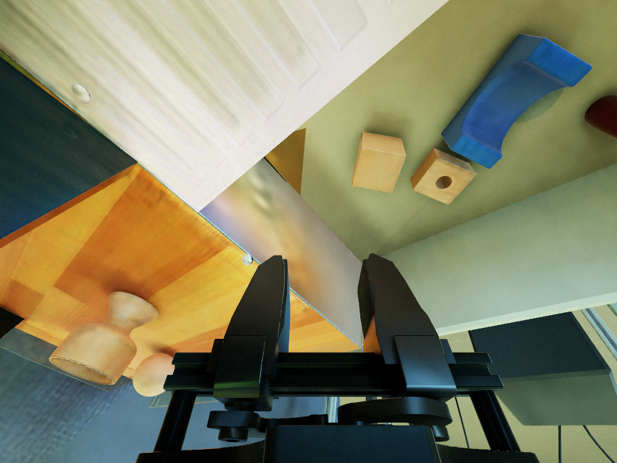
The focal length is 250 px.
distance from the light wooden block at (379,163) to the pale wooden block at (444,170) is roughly 48 mm
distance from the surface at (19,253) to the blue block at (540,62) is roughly 367 mm
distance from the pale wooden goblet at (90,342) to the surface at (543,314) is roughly 293 mm
